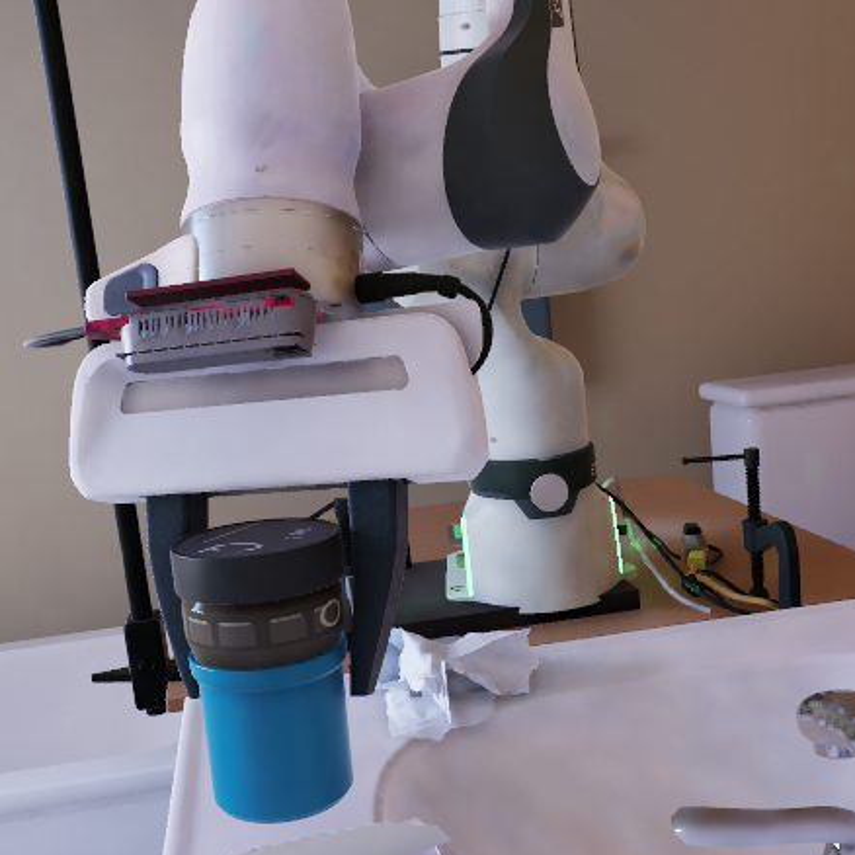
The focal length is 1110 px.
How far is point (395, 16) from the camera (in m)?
2.18
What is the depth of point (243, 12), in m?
0.52
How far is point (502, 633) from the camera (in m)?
0.74
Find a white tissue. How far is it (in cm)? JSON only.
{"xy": [422, 674], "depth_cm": 70.6}
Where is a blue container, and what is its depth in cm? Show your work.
Pixel: (297, 692)
Endpoints: (261, 601), (289, 821)
Apparent size = √((289 - 261)² + (821 - 601)²) = 222 px
Physical size ≈ 10.0 cm
Distance from the camera = focal length × physical size / apparent size = 1110 × 10.0 / 222 = 50.0 cm
